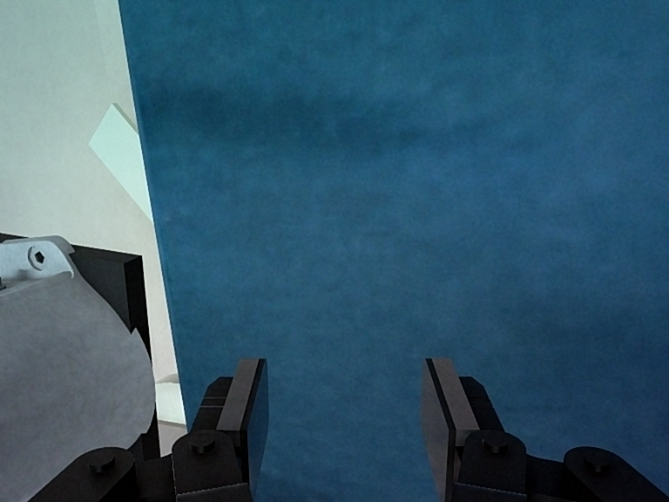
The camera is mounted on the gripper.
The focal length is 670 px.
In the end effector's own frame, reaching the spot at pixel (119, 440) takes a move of 0.144 m to the left, 0.161 m down and 0.228 m forward.
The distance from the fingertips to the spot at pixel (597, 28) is 0.206 m.
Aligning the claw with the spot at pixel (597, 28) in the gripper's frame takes 0.110 m to the right and 0.095 m up.
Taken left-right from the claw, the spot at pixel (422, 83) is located 0.040 m to the right.
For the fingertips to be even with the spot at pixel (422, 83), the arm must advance 0.178 m.
